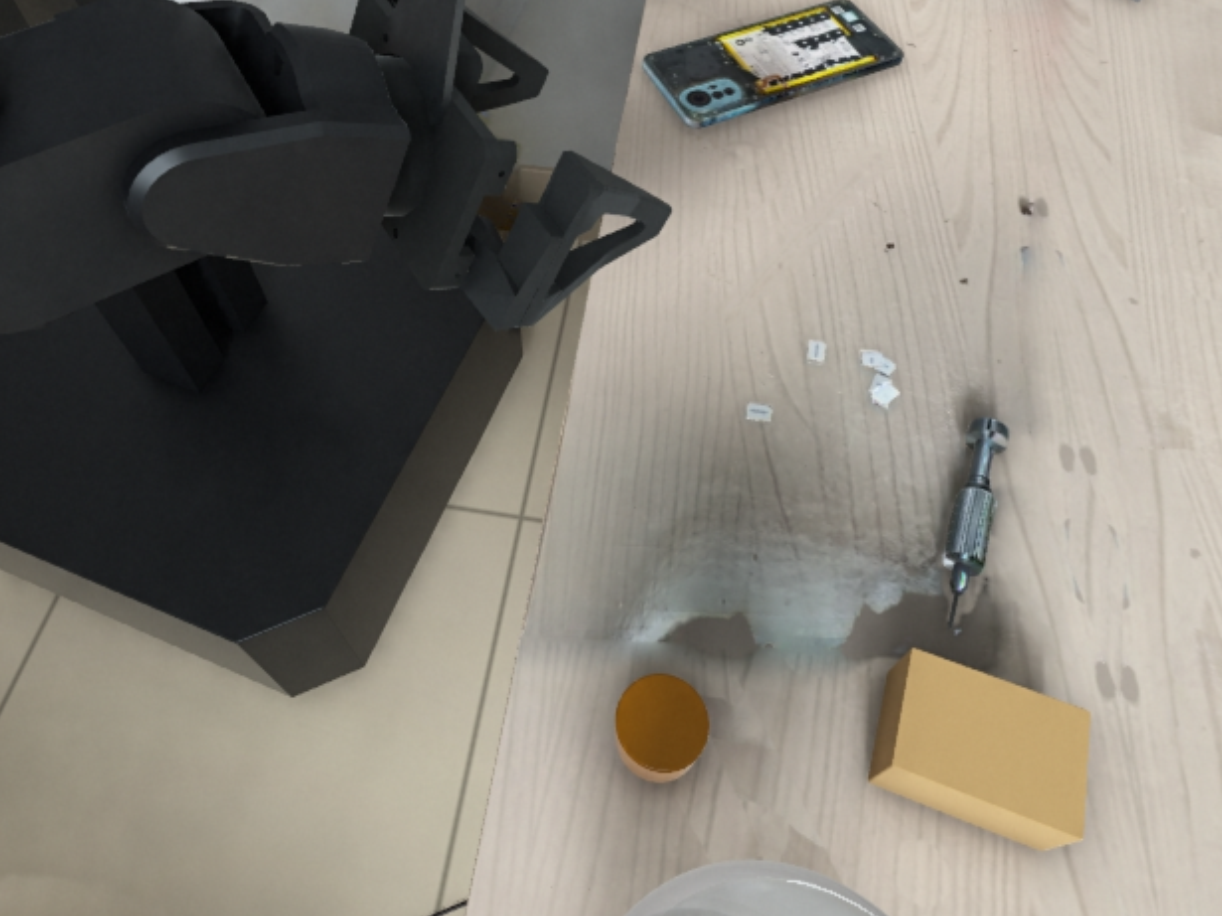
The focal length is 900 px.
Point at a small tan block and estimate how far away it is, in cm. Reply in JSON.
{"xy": [988, 734], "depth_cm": 33.1}
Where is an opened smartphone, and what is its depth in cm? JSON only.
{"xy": [763, 52], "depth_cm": 60.3}
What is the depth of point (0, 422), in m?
1.02
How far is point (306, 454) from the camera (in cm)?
99.6
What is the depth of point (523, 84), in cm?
41.2
